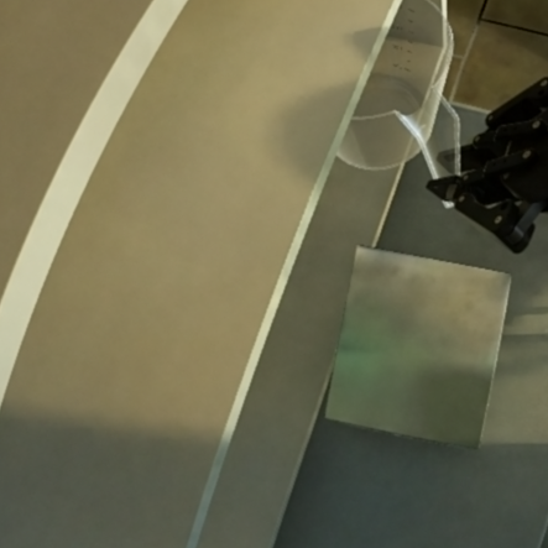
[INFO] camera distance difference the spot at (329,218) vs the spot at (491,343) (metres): 0.17
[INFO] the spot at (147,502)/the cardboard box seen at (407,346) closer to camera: spot at (147,502)
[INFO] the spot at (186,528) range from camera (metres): 0.29
